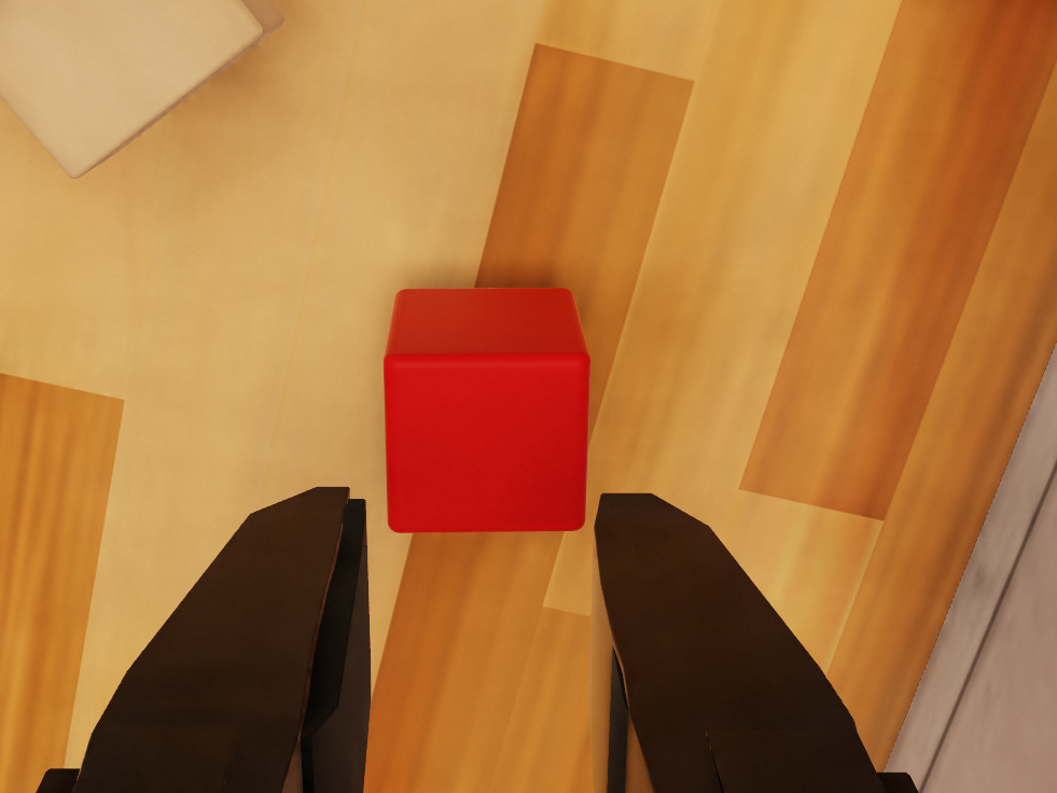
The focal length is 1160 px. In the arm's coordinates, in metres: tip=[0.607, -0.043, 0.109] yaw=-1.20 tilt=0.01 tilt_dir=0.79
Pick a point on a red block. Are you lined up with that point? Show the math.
Red block: at (495, 359)
Where the gripper would land: (479, 399)
Gap right in the image ≈ 0.003 m
Gap up in the image ≈ 0.007 m
Image right, in the arm's axes = (cos(yaw), sin(yaw)) = (cos(-1.20), sin(-1.20)) = (0.362, -0.932)
Image up, in the arm's axes = (-sin(yaw), cos(yaw)) = (0.932, 0.362)
Move = gap right * image right + gap up * image up = 0.003 * (0.362, -0.932) + 0.007 * (0.932, 0.362) = (0.008, 0.000) m
Goal = tip + move = (0.607, -0.043) + (0.008, 0.000) = (0.615, -0.043) m
Distance to move = sqrt(0.008^2 + 0.000^2) = 0.008 m
Lined up (within 0.02 m)? 0.008 < 0.02, so yes
